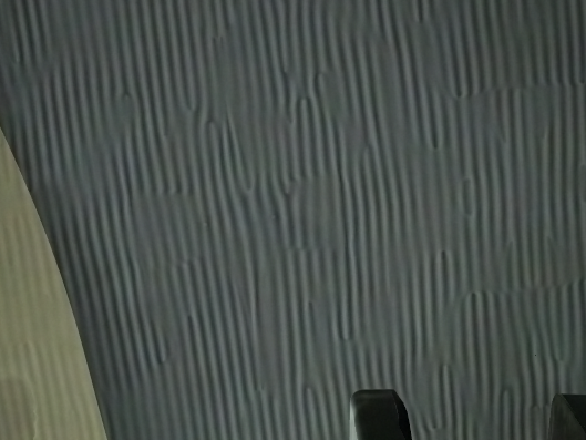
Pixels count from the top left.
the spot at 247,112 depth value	241mm
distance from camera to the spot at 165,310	248mm
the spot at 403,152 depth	244mm
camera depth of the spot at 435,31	240mm
